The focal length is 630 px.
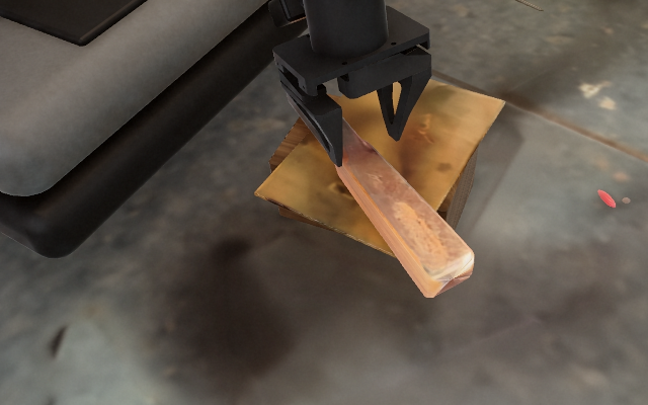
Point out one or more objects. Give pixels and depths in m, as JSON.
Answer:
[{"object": "rectangular block", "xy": [399, 204], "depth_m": 0.530}]

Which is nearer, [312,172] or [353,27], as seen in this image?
[353,27]

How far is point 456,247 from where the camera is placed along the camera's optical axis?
1.620ft

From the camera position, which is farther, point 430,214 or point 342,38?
point 430,214

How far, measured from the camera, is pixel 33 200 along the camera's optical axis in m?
0.574

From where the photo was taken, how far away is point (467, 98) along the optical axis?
2.150 feet

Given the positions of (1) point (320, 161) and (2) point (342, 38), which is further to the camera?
(1) point (320, 161)

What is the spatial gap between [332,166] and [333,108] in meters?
0.160

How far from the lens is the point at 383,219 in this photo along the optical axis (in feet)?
1.713

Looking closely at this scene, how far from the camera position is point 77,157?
1.884ft

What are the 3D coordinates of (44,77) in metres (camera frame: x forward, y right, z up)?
(0.554, -0.246, 0.110)

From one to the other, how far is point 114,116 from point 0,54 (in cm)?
11.7

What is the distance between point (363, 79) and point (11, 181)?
0.317 meters

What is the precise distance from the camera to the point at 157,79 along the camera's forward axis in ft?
2.047

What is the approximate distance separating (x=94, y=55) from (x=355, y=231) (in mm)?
288

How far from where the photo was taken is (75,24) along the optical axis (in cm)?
59.3

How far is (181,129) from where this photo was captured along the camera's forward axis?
0.672 metres

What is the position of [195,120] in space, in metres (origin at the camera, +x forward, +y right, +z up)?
(0.688, -0.140, 0.089)
